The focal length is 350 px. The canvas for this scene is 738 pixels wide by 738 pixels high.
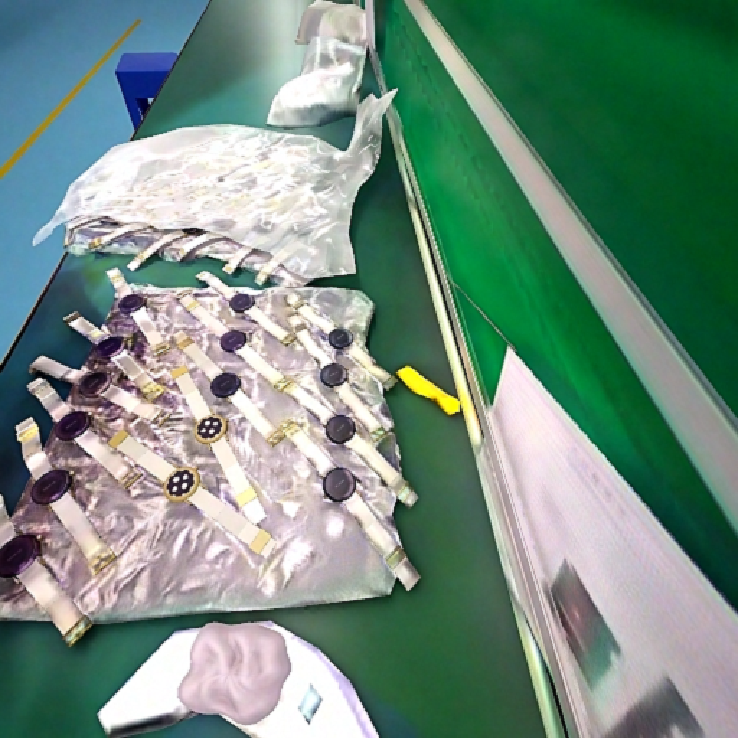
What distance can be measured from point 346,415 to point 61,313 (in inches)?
17.66

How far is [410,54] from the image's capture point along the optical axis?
0.696 m

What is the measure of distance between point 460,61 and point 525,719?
0.593 meters

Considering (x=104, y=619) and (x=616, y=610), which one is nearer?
(x=616, y=610)

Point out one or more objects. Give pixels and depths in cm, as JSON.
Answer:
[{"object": "silvery sheet", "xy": [170, 559], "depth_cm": 32.5}, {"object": "metal rail", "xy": [535, 575], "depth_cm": 28.5}, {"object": "white paper sheet", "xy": [624, 626], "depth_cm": 19.5}, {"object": "watch", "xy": [340, 339], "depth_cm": 46.8}, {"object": "translucent plastic sheet", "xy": [179, 179], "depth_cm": 65.0}, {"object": "white cloth", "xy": [355, 722], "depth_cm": 27.9}]

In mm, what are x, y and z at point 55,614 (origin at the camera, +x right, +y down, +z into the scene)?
(-270, 212, 297)

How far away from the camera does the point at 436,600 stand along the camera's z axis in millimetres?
332

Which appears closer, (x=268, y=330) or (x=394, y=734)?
(x=394, y=734)

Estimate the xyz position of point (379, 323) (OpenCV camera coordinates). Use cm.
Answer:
(1.6, -6.9, 52.1)

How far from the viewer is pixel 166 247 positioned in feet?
1.864

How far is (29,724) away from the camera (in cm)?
27.3

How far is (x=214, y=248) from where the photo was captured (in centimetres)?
57.1

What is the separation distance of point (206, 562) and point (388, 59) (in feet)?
3.833

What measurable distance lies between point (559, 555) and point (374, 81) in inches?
51.34

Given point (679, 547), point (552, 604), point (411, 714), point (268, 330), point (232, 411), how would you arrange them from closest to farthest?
point (679, 547)
point (552, 604)
point (411, 714)
point (232, 411)
point (268, 330)

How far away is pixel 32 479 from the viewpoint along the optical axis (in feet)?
1.153

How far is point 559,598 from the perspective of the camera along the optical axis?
262 mm

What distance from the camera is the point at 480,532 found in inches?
14.47
